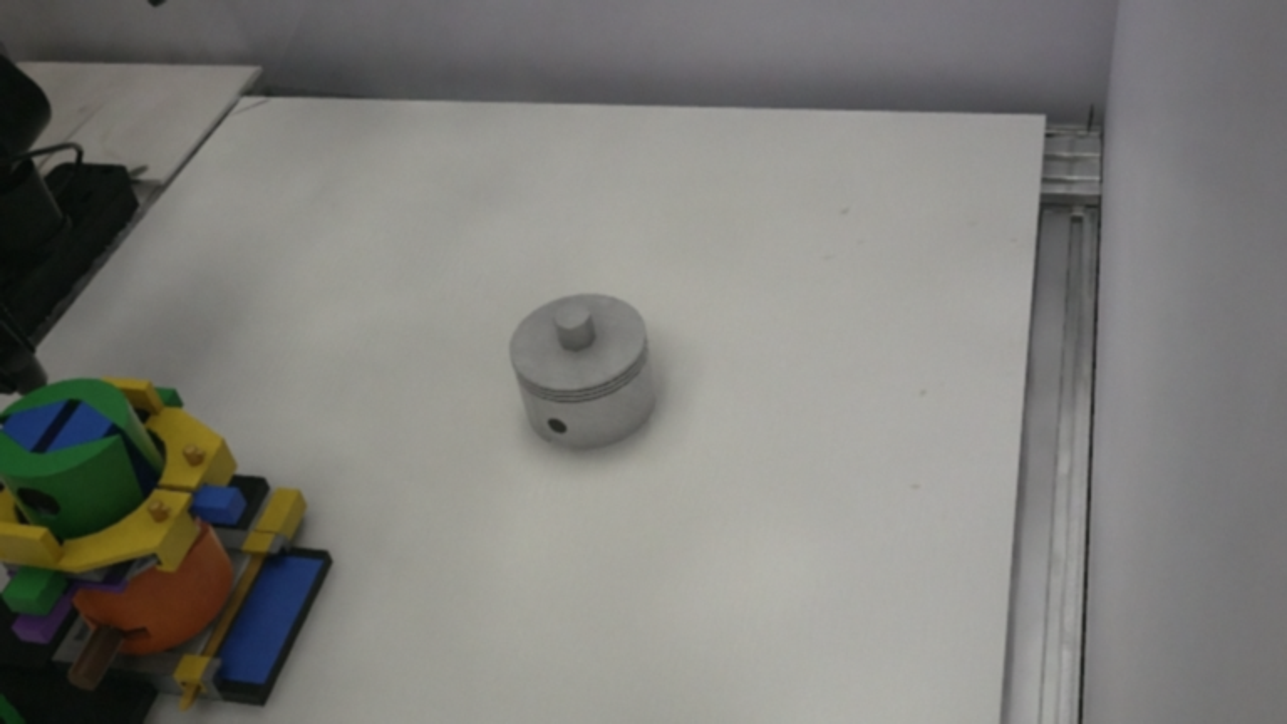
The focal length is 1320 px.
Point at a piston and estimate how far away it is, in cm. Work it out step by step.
Location: (614, 396)
Endpoints: (568, 296), (598, 447)
Size in the image = sqrt((598 - 568)^2 + (447 - 296)^2) = 154 px
Physical size ≈ 10.0 cm
Depth = focal length * physical size / size in the image = 1320 * 10.0 / 154 = 85.7 cm
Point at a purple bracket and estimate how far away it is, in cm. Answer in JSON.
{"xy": [29, 630], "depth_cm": 64.4}
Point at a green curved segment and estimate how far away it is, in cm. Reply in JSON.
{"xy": [108, 406], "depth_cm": 66.3}
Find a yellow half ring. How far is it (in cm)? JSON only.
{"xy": [171, 520], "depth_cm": 65.5}
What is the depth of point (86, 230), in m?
1.042
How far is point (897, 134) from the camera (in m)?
1.020
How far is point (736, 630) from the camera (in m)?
0.710
